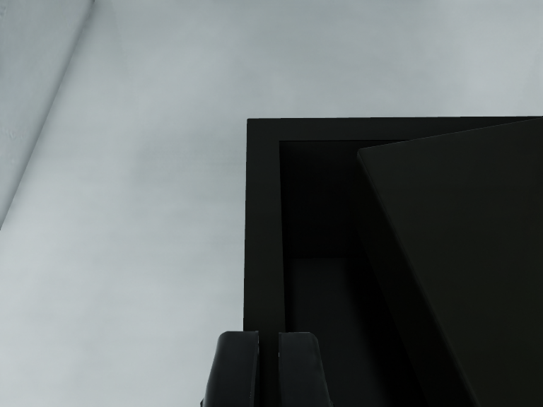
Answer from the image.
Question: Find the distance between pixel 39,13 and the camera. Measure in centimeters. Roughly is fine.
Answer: ~27 centimeters

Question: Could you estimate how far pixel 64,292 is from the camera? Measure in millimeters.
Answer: ~222 millimeters

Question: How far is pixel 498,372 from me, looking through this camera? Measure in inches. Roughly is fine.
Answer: ~3 inches

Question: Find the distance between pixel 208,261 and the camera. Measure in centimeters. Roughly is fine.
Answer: ~23 centimeters

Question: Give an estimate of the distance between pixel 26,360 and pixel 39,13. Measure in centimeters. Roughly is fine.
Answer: ~16 centimeters

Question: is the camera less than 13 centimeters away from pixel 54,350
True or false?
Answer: false

